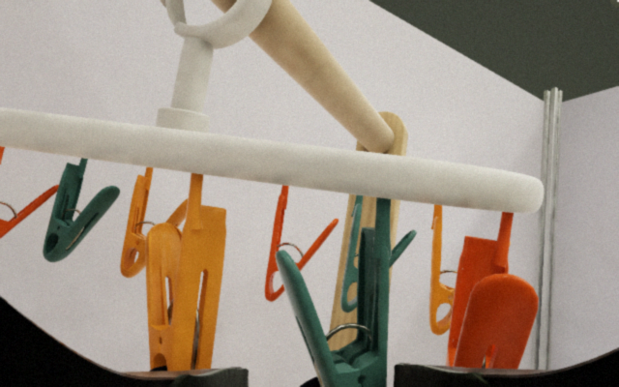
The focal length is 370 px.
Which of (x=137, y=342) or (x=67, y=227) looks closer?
(x=67, y=227)

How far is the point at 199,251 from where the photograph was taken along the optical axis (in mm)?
106

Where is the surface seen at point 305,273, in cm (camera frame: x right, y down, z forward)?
(-0.7, 12.5, 57.4)

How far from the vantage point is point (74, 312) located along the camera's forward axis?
16.97 inches

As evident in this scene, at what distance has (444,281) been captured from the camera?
0.712m

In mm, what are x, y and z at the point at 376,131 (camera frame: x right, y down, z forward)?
(58, -54, 314)

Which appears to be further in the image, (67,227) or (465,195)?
(67,227)

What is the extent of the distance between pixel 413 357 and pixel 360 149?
0.472 m

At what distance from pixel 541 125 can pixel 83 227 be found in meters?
1.012

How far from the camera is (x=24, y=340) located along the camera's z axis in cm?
2.4

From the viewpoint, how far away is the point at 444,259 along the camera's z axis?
28.23 inches

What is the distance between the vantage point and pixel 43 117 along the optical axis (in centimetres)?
11.0

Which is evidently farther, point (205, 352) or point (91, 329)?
point (91, 329)

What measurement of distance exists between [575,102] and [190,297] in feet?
3.501

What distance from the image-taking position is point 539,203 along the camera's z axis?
120mm

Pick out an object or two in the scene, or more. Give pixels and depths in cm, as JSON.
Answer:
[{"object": "wooden rack", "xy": [318, 74], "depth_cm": 23.1}, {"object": "white clip hanger", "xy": [487, 337], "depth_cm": 8.7}]

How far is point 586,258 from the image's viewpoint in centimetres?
79.0

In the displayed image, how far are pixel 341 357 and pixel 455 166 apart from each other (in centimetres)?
6.4
